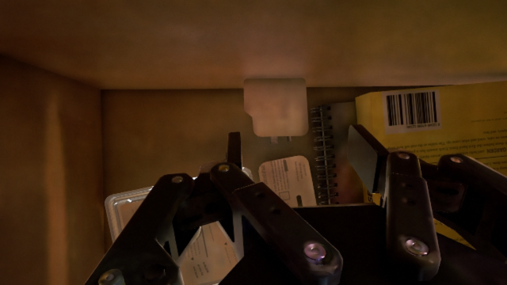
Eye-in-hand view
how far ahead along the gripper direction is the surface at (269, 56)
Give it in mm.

23 mm

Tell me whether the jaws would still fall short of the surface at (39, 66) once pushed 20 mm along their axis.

Yes

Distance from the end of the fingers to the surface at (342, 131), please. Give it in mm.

104 mm

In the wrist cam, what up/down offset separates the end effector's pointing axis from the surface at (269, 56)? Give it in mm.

Up by 43 mm

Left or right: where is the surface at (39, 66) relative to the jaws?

Left

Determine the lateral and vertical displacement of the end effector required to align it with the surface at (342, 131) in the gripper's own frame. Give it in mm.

Right by 59 mm, down by 31 mm

